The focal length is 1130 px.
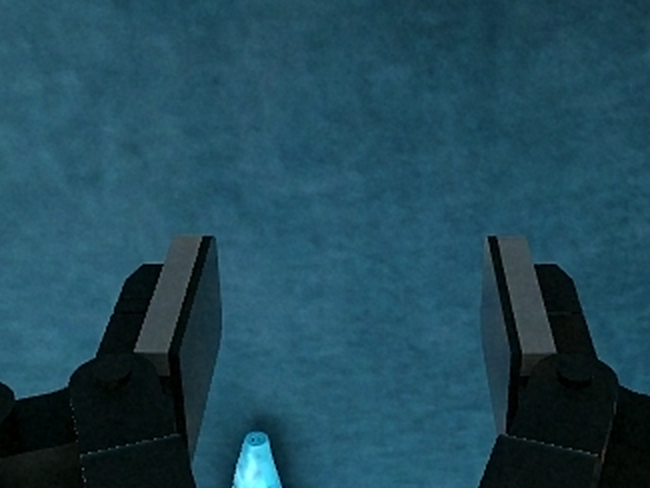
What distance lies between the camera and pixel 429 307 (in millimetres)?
376

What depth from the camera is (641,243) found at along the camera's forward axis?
362 mm

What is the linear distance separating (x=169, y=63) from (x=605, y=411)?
0.718ft

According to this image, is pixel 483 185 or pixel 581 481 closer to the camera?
pixel 581 481

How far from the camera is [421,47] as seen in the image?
331 millimetres

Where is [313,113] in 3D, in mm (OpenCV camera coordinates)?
(-4, -40, 343)

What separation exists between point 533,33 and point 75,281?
0.168m

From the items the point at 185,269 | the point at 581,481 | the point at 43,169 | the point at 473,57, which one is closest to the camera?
the point at 581,481

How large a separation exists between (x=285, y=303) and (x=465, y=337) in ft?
0.203

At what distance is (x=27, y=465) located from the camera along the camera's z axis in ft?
0.504

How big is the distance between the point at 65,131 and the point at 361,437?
14.9cm

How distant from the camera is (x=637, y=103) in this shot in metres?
0.338

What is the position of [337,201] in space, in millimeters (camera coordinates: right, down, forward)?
(4, -14, 358)

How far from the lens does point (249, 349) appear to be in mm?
387

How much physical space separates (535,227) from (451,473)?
0.342 ft

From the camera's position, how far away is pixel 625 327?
0.378 metres

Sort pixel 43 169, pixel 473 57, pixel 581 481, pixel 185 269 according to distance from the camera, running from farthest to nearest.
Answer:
pixel 43 169 → pixel 473 57 → pixel 185 269 → pixel 581 481

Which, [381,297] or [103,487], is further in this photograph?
[381,297]

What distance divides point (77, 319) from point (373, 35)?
14.0 centimetres

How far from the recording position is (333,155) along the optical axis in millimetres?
350

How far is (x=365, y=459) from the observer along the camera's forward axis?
40.9 centimetres

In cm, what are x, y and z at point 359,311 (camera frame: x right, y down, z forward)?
(1.1, 2.2, 37.8)
